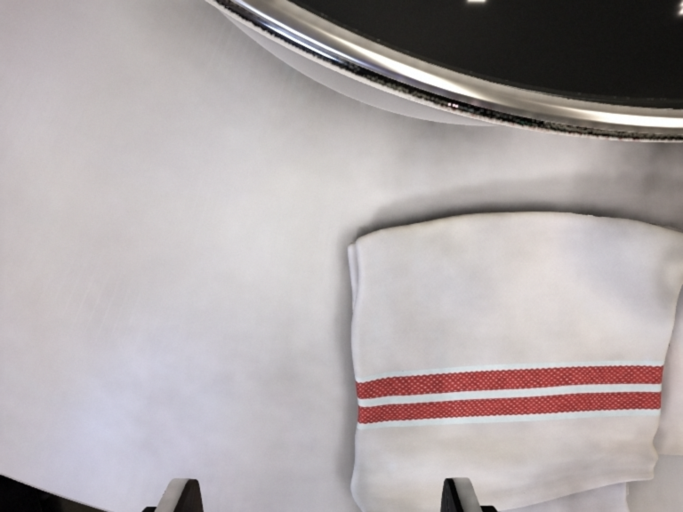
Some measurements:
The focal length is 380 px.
Along the camera's viewing axis, the spot at (253, 326) is 18.2 cm out.
Ranking the spot at (527, 510) and the spot at (247, 306) by depth, the farther comes out as the spot at (527, 510).
The spot at (193, 133) has a depth from the camera of 15.5 cm.
